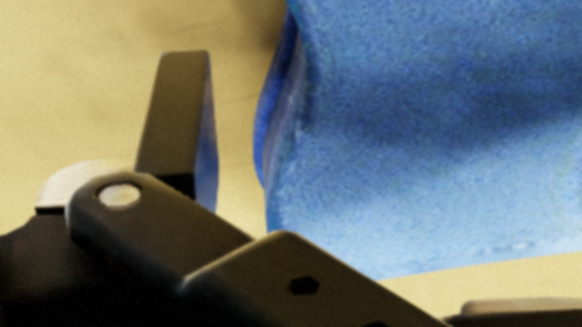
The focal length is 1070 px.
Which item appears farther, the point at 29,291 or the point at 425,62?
the point at 425,62

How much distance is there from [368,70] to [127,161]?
4.9cm

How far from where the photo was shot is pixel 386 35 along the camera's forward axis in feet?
0.526

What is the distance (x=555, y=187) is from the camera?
0.202m

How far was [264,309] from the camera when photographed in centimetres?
9.2

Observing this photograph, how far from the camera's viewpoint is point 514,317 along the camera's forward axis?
9.9cm

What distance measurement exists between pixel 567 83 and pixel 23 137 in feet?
0.367

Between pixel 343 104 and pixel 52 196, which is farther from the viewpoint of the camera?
pixel 343 104

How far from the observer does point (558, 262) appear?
0.914ft

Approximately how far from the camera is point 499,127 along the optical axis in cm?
18.3

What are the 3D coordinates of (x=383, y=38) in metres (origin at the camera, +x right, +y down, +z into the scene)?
(0.014, -0.019, 0.161)

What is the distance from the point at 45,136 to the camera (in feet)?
0.727

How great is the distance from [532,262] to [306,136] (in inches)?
4.66

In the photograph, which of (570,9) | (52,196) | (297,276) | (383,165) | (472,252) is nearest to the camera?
(297,276)

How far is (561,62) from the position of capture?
16.9cm

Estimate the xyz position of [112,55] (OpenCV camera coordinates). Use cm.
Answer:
(-3.3, -2.0, 19.9)

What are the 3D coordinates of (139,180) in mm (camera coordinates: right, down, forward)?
(-17, 2, 119)

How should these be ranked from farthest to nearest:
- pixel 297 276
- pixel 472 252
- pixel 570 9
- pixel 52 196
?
pixel 472 252 > pixel 570 9 > pixel 52 196 > pixel 297 276

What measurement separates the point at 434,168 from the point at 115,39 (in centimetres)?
6.3

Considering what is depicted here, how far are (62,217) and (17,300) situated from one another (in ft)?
0.048

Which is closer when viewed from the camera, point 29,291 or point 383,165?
point 29,291

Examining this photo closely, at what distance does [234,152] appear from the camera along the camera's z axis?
0.752ft
